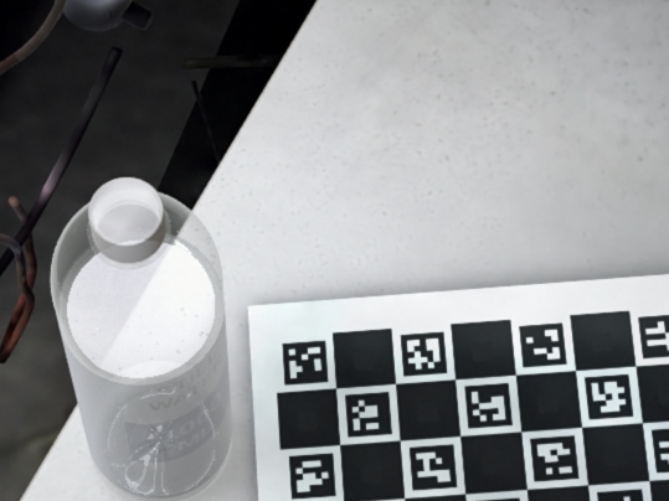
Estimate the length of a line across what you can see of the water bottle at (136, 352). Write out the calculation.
True size ~ 6.9 cm
Edges: (68, 362), (226, 340)
Size in pixels = sqrt((226 - 68)**2 + (362 - 340)**2) = 160 px
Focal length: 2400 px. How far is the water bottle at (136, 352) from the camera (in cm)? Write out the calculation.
Depth = focal length * true size / size in pixels = 2400 * 6.9 / 160 = 103.5 cm
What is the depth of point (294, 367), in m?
1.214
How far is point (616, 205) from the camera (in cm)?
125.5
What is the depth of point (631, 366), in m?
1.202
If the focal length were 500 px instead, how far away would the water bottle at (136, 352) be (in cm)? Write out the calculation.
Depth = focal length * true size / size in pixels = 500 * 6.9 / 160 = 21.6 cm
